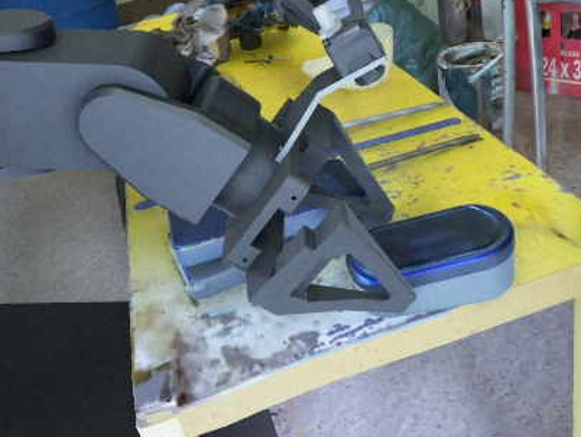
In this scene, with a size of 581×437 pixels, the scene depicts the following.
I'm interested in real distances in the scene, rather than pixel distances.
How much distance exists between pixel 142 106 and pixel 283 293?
114mm

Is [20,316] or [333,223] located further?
[20,316]

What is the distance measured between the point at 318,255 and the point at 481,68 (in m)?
1.313

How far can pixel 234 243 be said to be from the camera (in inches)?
13.50

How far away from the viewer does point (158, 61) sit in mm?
334

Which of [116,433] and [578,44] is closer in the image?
[116,433]

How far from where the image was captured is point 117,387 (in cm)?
74.7

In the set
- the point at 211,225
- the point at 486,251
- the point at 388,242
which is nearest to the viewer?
the point at 486,251

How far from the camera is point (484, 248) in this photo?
387 mm

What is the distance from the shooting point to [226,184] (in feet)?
1.138

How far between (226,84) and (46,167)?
3.98 inches

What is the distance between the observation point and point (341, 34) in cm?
32.1

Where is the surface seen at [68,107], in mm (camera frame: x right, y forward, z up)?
(-108, 324, 54)

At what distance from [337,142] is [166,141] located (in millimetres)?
132

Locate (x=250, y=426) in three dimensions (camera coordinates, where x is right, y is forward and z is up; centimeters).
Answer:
(-4.6, 78.0, -24.0)

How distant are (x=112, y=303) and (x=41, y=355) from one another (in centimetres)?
10.7

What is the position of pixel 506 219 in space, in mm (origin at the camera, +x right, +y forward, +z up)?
(133, 404, 0)

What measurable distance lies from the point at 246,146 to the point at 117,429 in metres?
0.471

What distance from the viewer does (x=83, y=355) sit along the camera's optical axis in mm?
806

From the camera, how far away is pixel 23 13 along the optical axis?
0.338 meters

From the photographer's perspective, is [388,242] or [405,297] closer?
[405,297]

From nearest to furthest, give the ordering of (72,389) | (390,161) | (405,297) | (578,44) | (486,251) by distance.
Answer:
(405,297)
(486,251)
(390,161)
(72,389)
(578,44)

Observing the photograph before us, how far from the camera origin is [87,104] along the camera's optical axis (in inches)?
12.32
